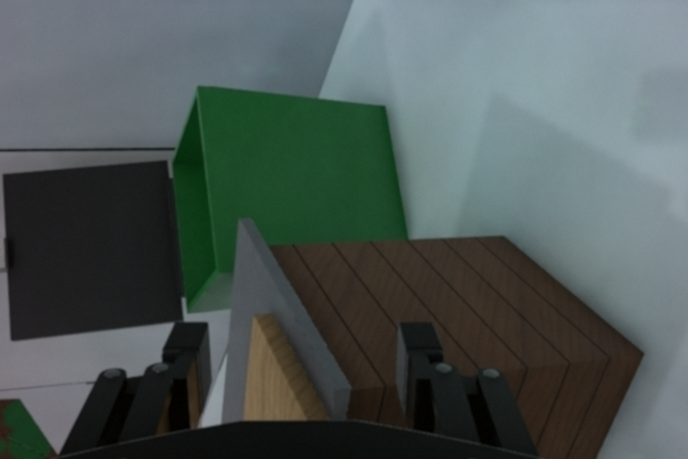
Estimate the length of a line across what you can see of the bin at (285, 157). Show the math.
True size ≈ 25.5 cm
Opposite edges: (7, 278), (389, 128)
Size in pixels = √((389 − 7)² + (278 − 128)²) = 410 px
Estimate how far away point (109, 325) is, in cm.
43.7
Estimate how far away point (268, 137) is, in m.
0.38
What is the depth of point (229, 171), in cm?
36.5
